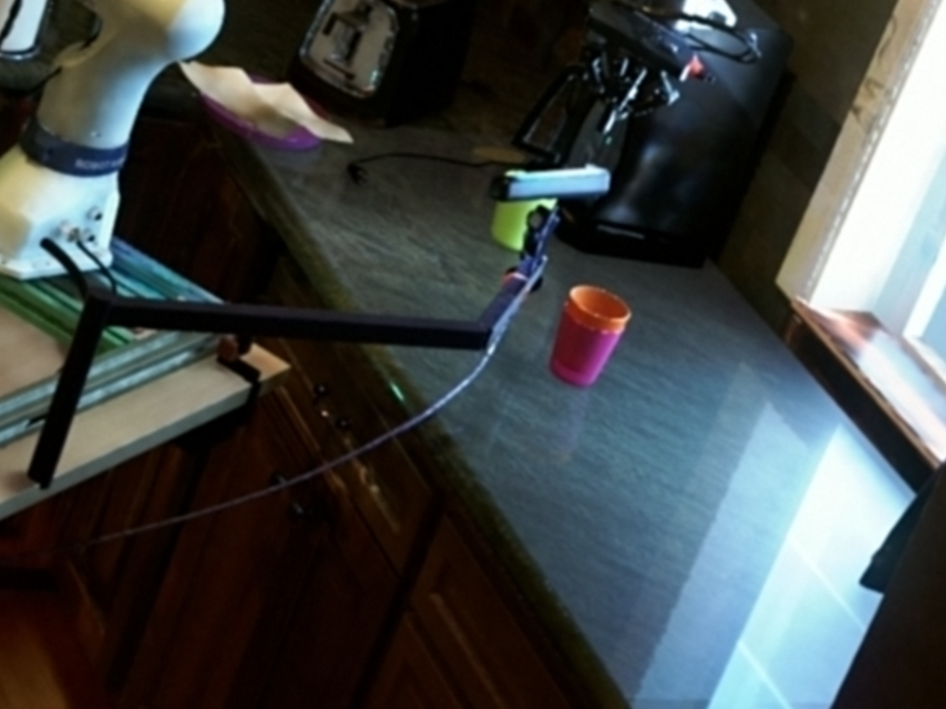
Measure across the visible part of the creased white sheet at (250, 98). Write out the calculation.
True span ≈ 23.9 cm
Edge pixels: (184, 71), (350, 138)
Apparent span = sqrt((350 - 184)^2 + (138 - 71)^2) = 179 px
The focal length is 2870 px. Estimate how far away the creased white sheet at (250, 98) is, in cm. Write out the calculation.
Depth = focal length * true span / apparent span = 2870 * 23.9 / 179 = 383.2 cm
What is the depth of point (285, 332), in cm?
305.6
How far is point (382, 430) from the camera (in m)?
3.370
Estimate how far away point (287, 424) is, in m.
3.588
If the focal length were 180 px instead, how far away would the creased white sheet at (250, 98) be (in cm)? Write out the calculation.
Depth = focal length * true span / apparent span = 180 * 23.9 / 179 = 24.0 cm
